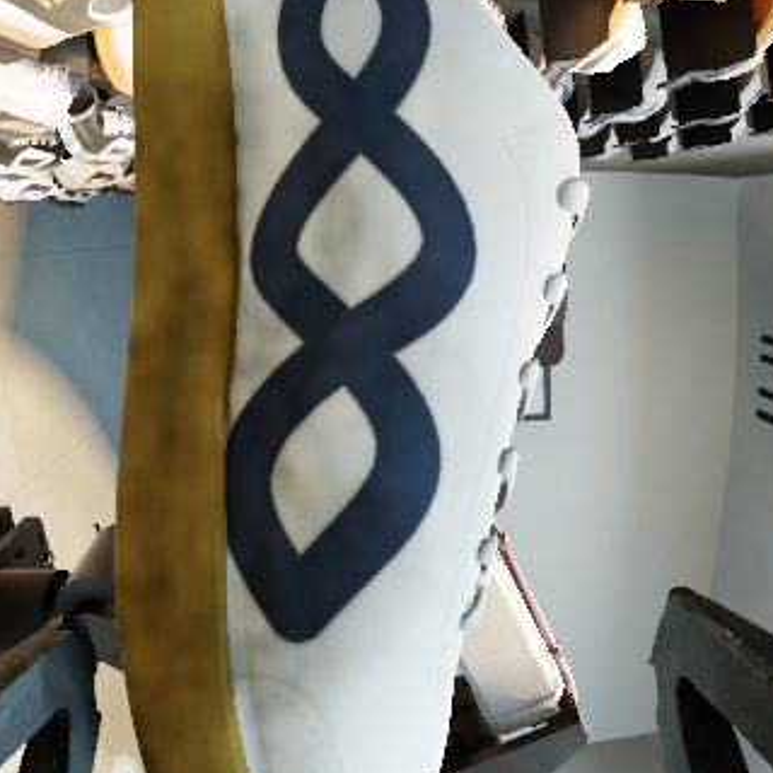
Prompt: How much left-right adjustment before the fingers are lined up with the surface at (353, 129)? Report lengths in mm.
Response: left by 3 millimetres

Prompt: how far forward must the claw go to be level with the white sneaker near (387, 107)
Report lengths in mm.
Response: 53 millimetres

Prompt: do i go right to grab the surface at (460, 607)?
Response: yes

Prompt: How far ahead of the fingertips, along the gripper's axis, is the surface at (373, 279)? Report lengths in mm.
Response: 37 millimetres

Prompt: Does the robot need to move its hand up or down, as its camera sees things, to point at the white sneaker near (387, 107)?
Response: up

Prompt: Measure how far the surface at (373, 279) sits above or below the gripper's centerline in the wrist view. Report lengths in mm.
Response: up by 45 millimetres

Prompt: How far forward of the tool tip is the surface at (460, 607), along the tool axis? Report lengths in mm.
Response: 15 millimetres

